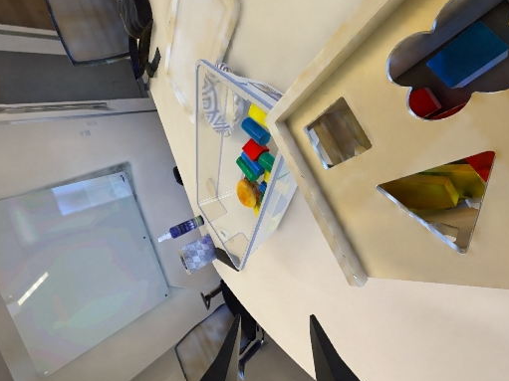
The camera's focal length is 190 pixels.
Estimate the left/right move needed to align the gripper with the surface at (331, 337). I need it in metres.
0.133 m right
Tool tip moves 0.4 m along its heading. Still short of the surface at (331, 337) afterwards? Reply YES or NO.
NO
